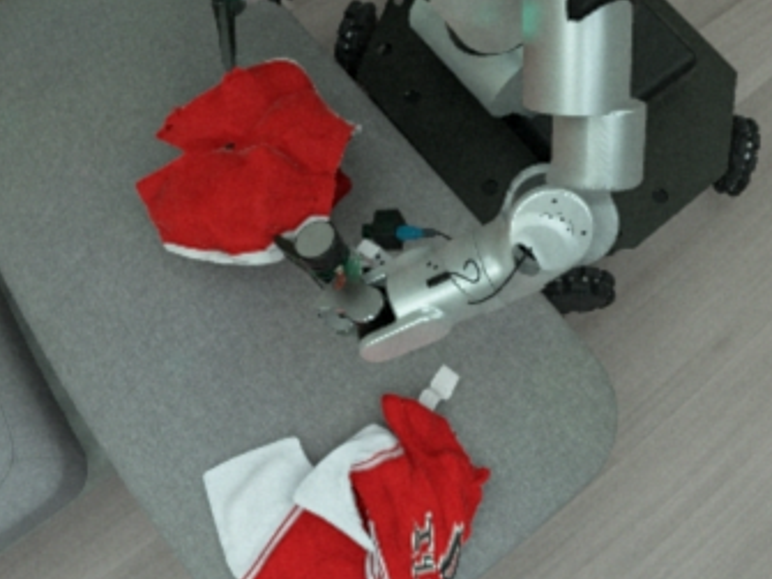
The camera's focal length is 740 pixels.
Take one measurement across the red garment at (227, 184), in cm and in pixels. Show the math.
Real size ≈ 25.4 cm
Endpoints: (166, 248), (317, 92)
Size in the image = √((317 − 166)² + (248 − 92)²) = 217 px
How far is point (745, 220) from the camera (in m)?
1.33
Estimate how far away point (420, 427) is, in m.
0.79
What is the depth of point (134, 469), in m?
0.82
